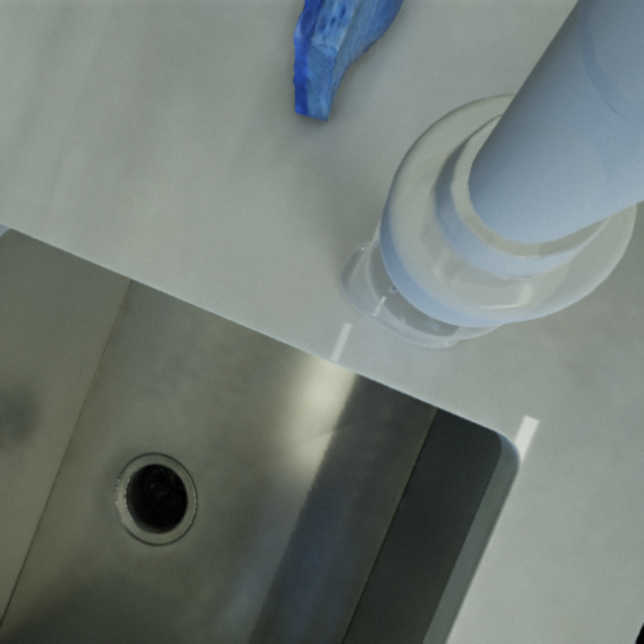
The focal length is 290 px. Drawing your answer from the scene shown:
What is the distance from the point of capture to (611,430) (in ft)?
0.520

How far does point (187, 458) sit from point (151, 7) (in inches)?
17.05

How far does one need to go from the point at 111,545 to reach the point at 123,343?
26.5 centimetres

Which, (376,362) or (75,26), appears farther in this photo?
(75,26)

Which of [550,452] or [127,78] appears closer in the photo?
[550,452]

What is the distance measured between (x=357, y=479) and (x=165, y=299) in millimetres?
325

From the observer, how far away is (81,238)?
0.207 metres

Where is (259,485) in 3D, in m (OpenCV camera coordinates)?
(-0.077, 0.199, 0.356)

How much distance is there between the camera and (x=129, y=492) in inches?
15.45

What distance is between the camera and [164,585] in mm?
370

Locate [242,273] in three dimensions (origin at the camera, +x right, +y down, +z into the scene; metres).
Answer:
(-0.052, -0.032, 0.190)

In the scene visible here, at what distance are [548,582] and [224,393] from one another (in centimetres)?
32.4

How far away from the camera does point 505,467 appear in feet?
0.573

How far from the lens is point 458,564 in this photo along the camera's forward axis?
0.599 feet

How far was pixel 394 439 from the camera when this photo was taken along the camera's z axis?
333mm

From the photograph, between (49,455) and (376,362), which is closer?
(376,362)

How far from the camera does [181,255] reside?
0.196m
